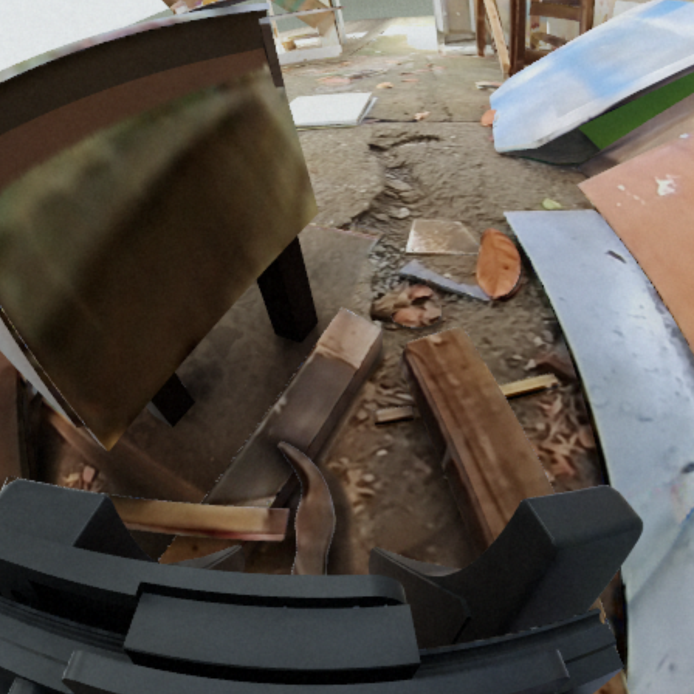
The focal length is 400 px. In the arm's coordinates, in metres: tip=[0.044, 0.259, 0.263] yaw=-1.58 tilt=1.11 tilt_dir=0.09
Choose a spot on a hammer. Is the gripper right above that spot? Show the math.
Hammer: at (158, 515)
Where the gripper would land: (344, 596)
Offset right in the image ~ -0.136 m
Offset up in the image ~ 0.052 m
Image right, in the arm's axes = (cos(yaw), sin(yaw)) = (cos(-1.58), sin(-1.58)) = (-0.009, -1.000)
Image up, in the arm's axes = (-sin(yaw), cos(yaw)) = (1.000, -0.009)
Move = offset right * image right + offset up * image up = -0.136 * (-0.009, -1.000) + 0.052 * (1.000, -0.009) = (0.053, 0.136) m
Target = tip + move = (0.044, 0.259) + (0.053, 0.136) = (0.097, 0.395) m
Distance to move = sqrt(0.053**2 + 0.136**2) = 0.146 m
Lined up (within 0.02 m)? 0.146 >= 0.02, so no
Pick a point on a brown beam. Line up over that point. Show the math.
Brown beam: at (465, 415)
Where the gripper would land: (344, 596)
Offset right in the image ~ 0.106 m
Offset up in the image ~ 0.126 m
Image right, in the arm's axes = (cos(yaw), sin(yaw)) = (cos(-1.58), sin(-1.58)) = (-0.009, -1.000)
Image up, in the arm's axes = (-sin(yaw), cos(yaw)) = (1.000, -0.009)
Move = offset right * image right + offset up * image up = 0.106 * (-0.009, -1.000) + 0.126 * (1.000, -0.009) = (0.125, -0.107) m
Target = tip + move = (0.044, 0.259) + (0.125, -0.107) = (0.169, 0.152) m
Distance to move = sqrt(0.125**2 + (-0.107)**2) = 0.165 m
Lined up before moving (within 0.02 m)? 0.165 >= 0.02, so no
